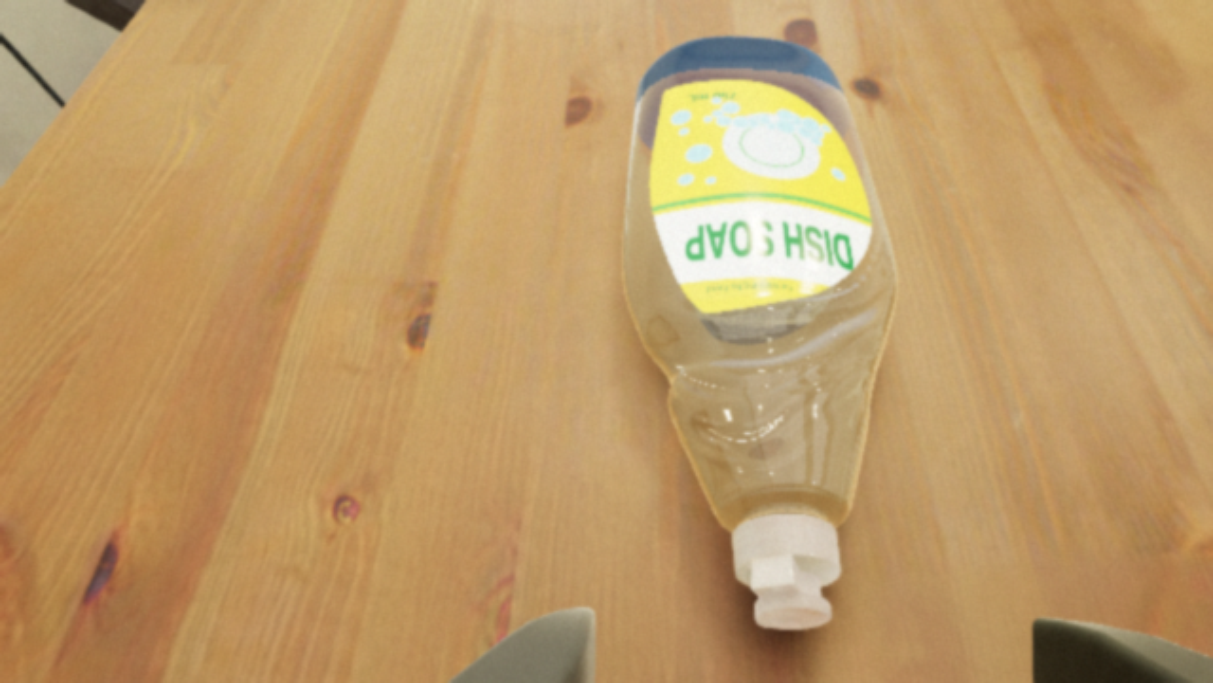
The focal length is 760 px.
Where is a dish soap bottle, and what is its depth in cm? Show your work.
Pixel: (749, 167)
Opposite edges: (623, 289), (896, 275)
Size in the image = sqrt((896 - 623)^2 + (289 - 275)^2) = 273 px
Real size ≈ 9.8 cm
Depth = focal length * real size / size in the image = 760 * 9.8 / 273 = 27.3 cm
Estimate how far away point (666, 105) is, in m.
0.32
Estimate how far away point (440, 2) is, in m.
0.47
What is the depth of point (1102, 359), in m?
0.29
